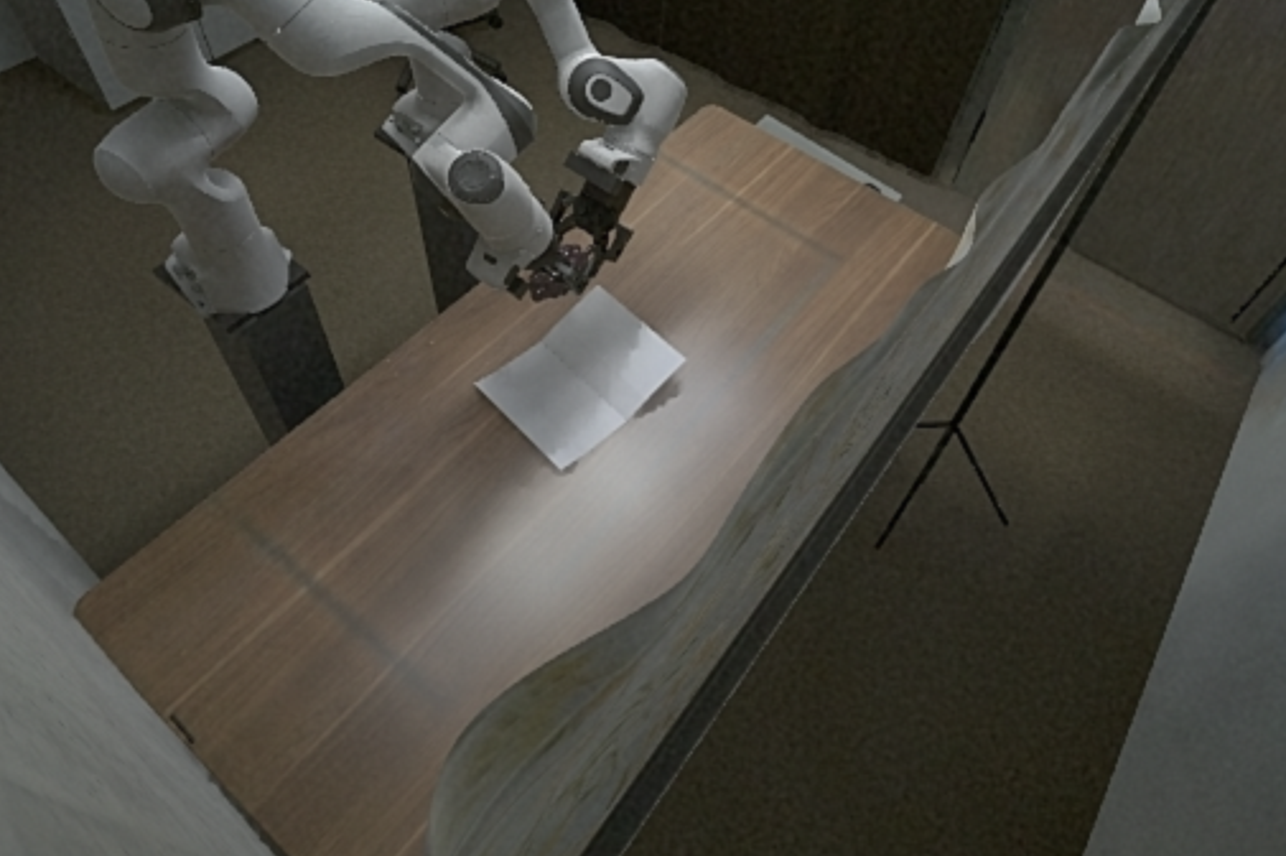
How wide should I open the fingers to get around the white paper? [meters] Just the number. 0.27
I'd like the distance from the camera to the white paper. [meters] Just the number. 1.48
